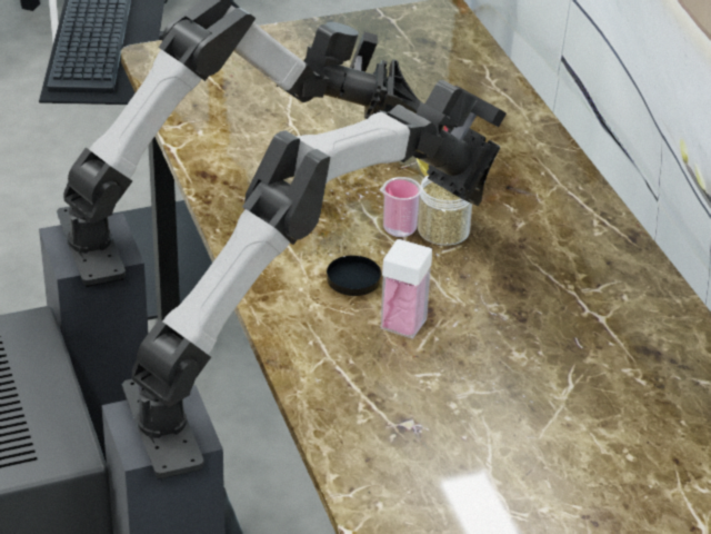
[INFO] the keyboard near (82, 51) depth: 3.31 m
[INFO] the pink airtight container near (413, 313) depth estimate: 2.56 m
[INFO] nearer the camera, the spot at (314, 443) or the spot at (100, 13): the spot at (314, 443)
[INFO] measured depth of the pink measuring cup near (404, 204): 2.74 m
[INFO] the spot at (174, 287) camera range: 3.53 m
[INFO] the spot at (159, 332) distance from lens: 2.35 m
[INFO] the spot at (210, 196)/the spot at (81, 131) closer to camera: the spot at (210, 196)
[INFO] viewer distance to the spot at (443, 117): 2.54 m
